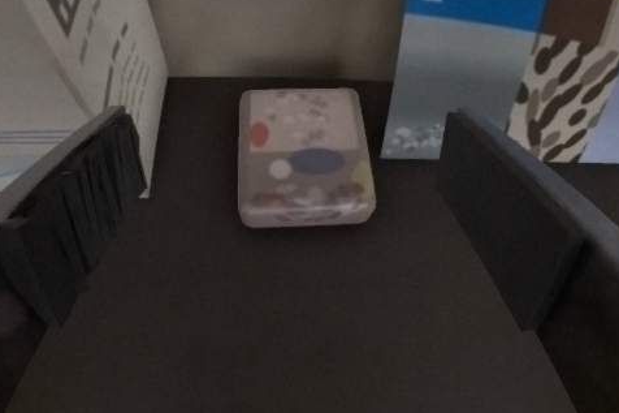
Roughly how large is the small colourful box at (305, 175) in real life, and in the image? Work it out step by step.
Actual size ≈ 6.0 cm
Edge pixels: (303, 88), (307, 225)
Apparent size = √((307 − 303)² + (225 − 88)²) = 137 px
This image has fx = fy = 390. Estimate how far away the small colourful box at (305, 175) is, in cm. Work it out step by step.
Depth = focal length × actual size ÷ apparent size = 390 × 6.0 ÷ 137 = 17.1 cm
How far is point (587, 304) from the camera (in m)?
0.037
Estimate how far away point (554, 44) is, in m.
0.135
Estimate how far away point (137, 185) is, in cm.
8.4
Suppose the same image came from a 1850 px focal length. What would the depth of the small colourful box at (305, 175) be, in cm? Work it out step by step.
Depth = focal length × actual size ÷ apparent size = 1850 × 6.0 ÷ 137 = 81.0 cm
